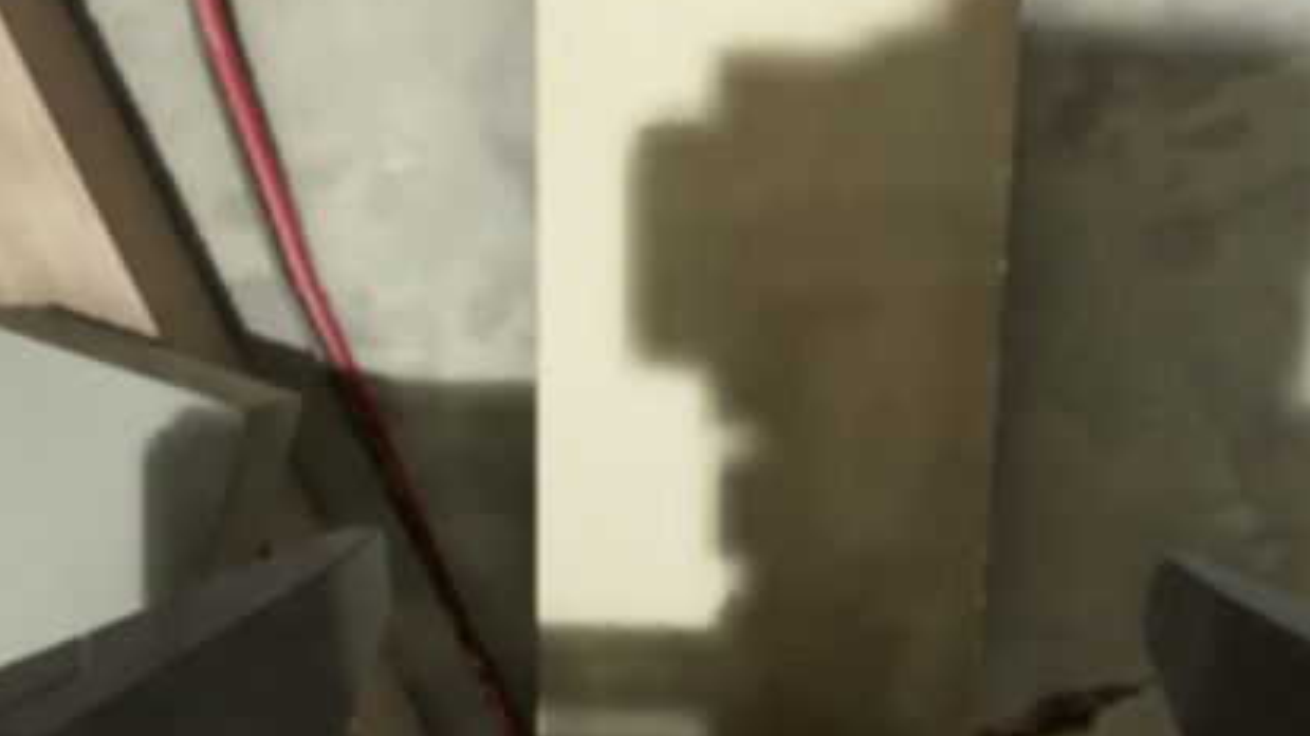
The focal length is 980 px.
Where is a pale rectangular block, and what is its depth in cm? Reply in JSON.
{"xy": [724, 115], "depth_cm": 12.2}
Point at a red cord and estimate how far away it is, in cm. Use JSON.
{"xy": [372, 436], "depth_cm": 16.1}
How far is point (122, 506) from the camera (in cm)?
12.7
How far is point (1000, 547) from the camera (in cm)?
16.4
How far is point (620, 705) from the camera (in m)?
0.133
